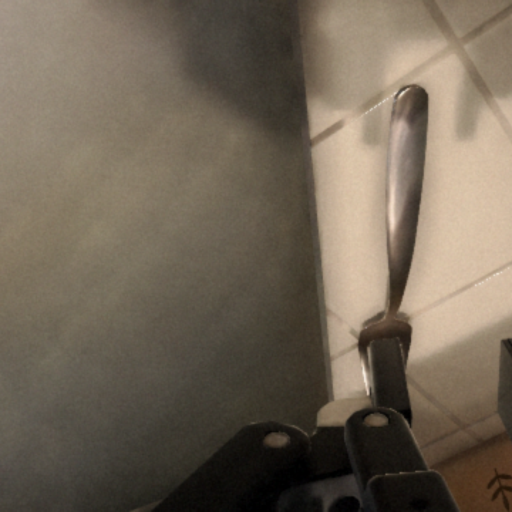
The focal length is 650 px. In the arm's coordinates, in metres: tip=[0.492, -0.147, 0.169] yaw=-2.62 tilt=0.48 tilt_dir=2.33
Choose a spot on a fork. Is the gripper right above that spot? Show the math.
Fork: pixel (401, 194)
Where the gripper would land: (378, 141)
Offset right in the picture ≈ 0.008 m
Offset up in the picture ≈ -0.020 m
Picture right, in the arm's axes = (cos(yaw), sin(yaw)) = (cos(-2.62), sin(-2.62)) = (-0.867, -0.498)
Picture up, in the arm's axes = (-sin(yaw), cos(yaw)) = (0.498, -0.867)
Move = offset right × picture right + offset up × picture up = 0.008 × (-0.867, -0.498) + (-0.020) × (0.498, -0.867) = (-0.017, 0.013) m
Goal = tip + move = (0.492, -0.147) + (-0.017, 0.013) = (0.475, -0.134) m
Distance to move = √((-0.017)² + 0.013²) = 0.021 m
Lined up (within 0.02 m)? 0.021 ≥ 0.02, so no
